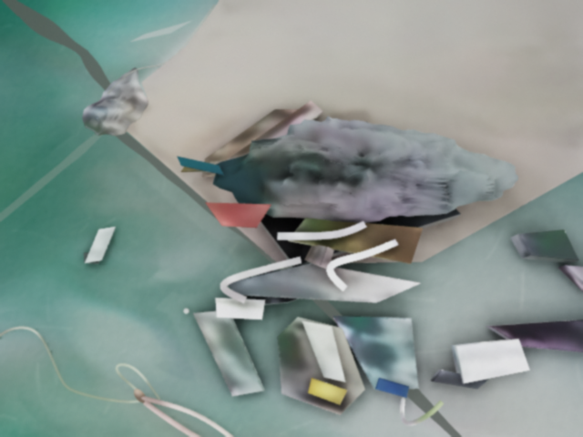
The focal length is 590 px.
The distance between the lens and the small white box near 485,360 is 25.4in.
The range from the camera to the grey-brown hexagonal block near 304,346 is 25.9in.
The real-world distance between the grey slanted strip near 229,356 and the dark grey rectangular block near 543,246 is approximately 14.7in.
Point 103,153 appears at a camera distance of 28.9in.
